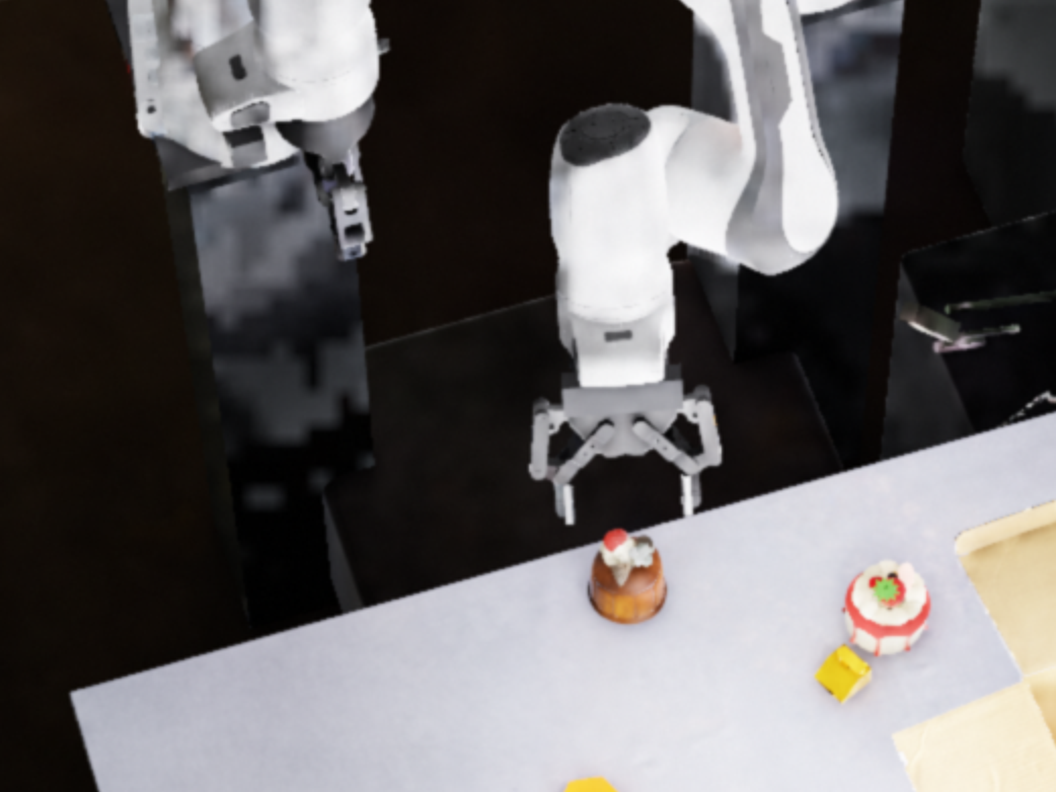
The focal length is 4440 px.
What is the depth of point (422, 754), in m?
3.50
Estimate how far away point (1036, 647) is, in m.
3.32
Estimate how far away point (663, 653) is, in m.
3.52
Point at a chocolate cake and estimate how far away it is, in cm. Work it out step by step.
Location: (631, 564)
Edge pixels: (590, 576), (662, 576)
Size in pixels = 662 − 590 = 72 px
Physical size ≈ 5.7 cm
Depth = focal length × physical size ÷ size in pixels = 4440 × 5.7 ÷ 72 = 351.5 cm
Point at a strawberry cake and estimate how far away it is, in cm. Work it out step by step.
Location: (882, 592)
Edge pixels: (879, 561), (892, 653)
Size in pixels = √((892 − 879)² + (653 − 561)²) = 93 px
Physical size ≈ 7.4 cm
Depth = focal length × physical size ÷ size in pixels = 4440 × 7.4 ÷ 93 = 353.3 cm
